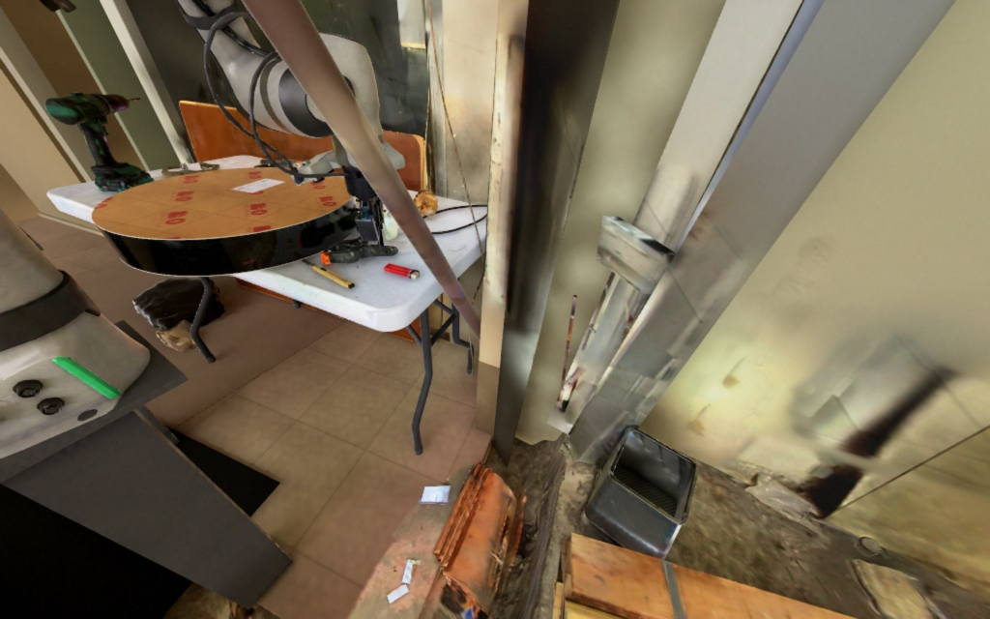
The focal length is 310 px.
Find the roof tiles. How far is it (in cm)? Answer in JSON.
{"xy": [490, 508], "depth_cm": 92.7}
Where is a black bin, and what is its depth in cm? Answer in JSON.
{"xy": [634, 481], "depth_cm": 79.4}
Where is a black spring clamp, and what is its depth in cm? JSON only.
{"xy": [353, 253], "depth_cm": 66.5}
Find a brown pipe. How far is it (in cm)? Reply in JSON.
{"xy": [317, 75], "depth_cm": 27.0}
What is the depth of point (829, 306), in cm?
54.9
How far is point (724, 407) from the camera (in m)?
0.745
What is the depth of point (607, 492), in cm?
64.7
